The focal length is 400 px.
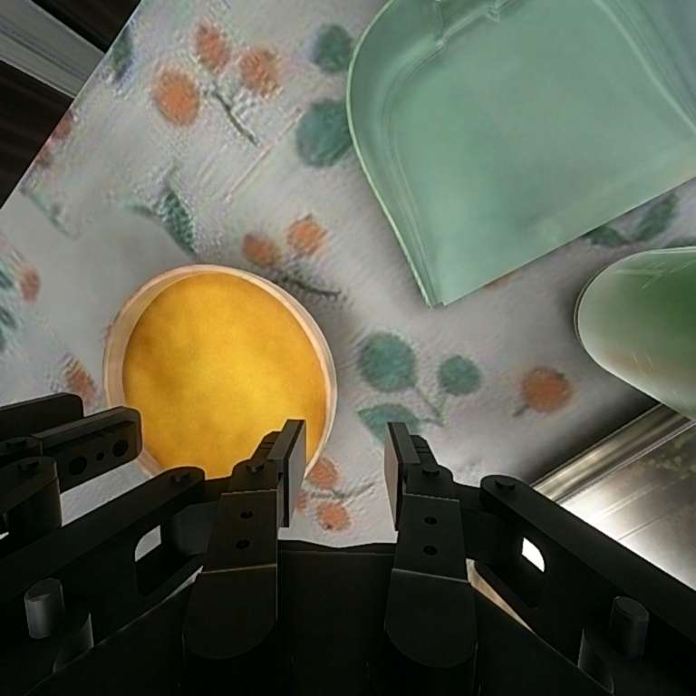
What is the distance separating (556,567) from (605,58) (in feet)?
0.676

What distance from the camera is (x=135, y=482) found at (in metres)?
0.273

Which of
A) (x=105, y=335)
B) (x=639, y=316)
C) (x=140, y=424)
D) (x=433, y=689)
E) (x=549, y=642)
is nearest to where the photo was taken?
(x=433, y=689)

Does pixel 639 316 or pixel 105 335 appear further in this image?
pixel 105 335

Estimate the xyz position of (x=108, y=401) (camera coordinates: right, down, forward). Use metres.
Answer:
(-0.119, 0.026, 0.198)

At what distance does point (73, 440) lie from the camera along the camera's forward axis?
0.456 ft

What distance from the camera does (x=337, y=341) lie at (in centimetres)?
22.5

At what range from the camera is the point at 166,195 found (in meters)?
0.233

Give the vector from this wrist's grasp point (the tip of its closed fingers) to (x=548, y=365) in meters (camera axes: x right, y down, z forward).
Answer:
(0.103, -0.029, 0.055)

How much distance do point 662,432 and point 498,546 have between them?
0.132 metres

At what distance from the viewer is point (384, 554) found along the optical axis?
79mm

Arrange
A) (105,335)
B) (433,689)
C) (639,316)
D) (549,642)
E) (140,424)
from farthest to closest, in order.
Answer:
(105,335) → (140,424) → (639,316) → (549,642) → (433,689)

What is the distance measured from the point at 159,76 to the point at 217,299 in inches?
5.44

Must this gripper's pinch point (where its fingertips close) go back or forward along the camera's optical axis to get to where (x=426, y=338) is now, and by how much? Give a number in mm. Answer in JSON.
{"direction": "forward", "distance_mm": 65}

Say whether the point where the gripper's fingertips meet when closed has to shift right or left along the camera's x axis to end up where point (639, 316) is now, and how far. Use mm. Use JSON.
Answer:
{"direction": "right", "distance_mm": 96}

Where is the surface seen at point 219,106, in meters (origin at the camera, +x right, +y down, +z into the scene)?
(-0.070, -0.131, 0.217)

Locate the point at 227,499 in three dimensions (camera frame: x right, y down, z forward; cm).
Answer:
(-2.6, 3.2, 8.5)

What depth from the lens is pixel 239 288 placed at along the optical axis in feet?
0.600

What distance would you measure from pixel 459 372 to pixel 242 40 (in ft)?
0.683

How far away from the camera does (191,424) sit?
20.3 cm

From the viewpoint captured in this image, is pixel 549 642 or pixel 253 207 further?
pixel 253 207

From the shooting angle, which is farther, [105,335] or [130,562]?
[105,335]

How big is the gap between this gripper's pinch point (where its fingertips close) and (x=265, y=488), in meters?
0.053

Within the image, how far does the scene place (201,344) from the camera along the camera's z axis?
0.196m

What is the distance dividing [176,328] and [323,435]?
90 millimetres

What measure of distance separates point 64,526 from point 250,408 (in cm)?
11.4

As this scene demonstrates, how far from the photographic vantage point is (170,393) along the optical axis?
203mm
